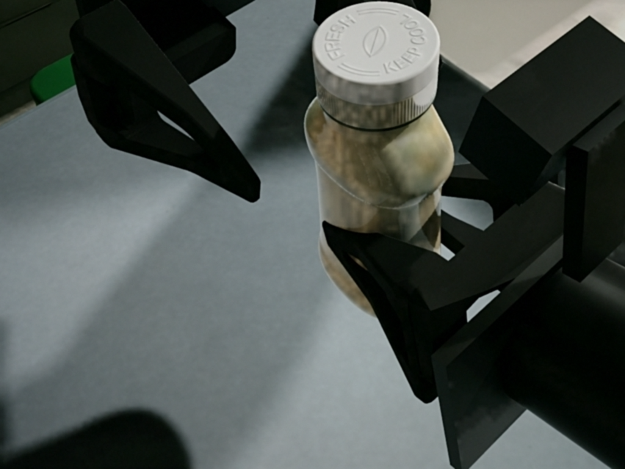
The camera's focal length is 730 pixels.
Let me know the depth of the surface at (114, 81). Measured from the camera, the surface at (114, 81) is 254 mm away.
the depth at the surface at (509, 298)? The range from the camera to the surface at (509, 298) is 221 mm.
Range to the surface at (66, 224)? From the viewpoint of this photo, the surface at (66, 224) is 505 mm away.
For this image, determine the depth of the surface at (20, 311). The surface at (20, 311) appears at a camera distance of 467 mm.
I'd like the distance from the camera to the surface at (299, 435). The camera sees the surface at (299, 435) at a depth of 407 mm.
